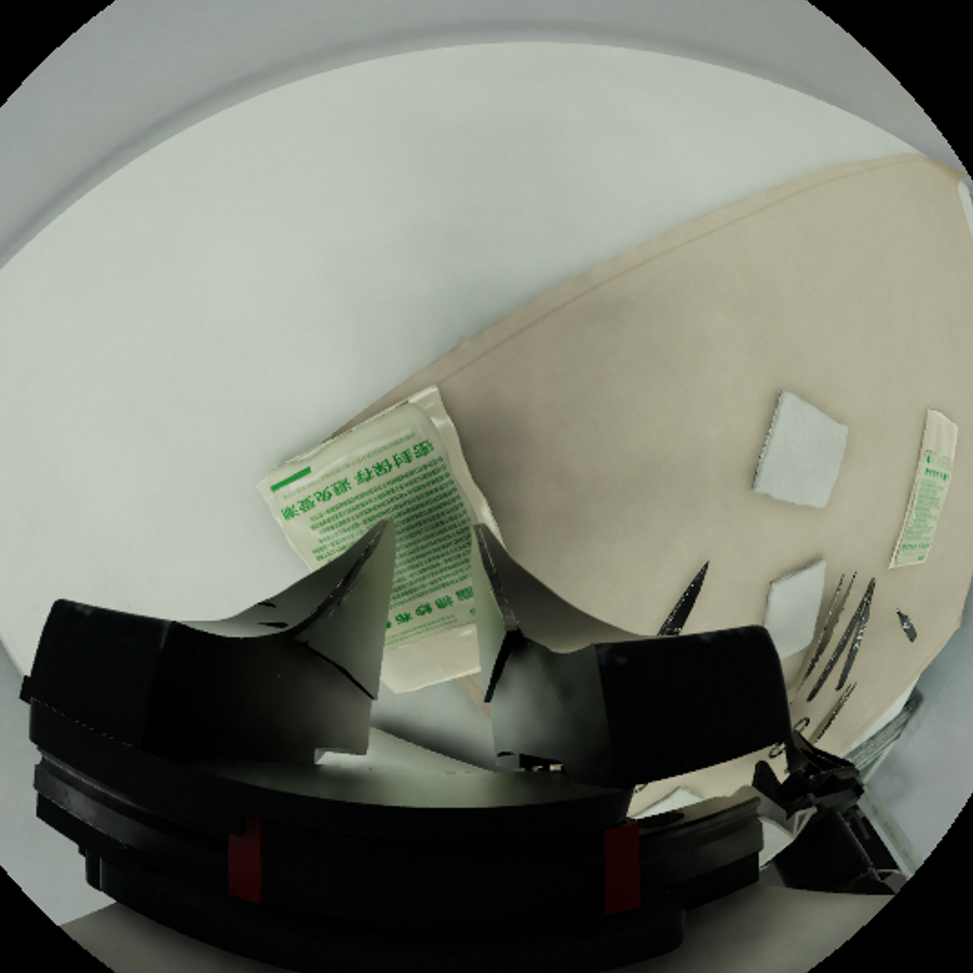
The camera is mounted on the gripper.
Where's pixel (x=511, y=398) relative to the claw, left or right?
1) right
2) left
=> 1
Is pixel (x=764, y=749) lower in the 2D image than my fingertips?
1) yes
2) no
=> 1
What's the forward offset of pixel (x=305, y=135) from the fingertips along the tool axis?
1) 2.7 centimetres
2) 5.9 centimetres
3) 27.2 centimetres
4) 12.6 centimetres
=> 4
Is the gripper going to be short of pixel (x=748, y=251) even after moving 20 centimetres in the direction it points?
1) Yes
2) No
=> 2
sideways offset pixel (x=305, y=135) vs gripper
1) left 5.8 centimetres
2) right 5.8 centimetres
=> 1
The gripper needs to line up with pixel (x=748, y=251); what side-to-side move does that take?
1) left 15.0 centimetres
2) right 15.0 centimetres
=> 2
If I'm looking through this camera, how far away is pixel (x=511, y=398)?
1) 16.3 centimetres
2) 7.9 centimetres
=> 1
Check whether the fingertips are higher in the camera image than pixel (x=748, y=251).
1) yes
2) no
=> 2
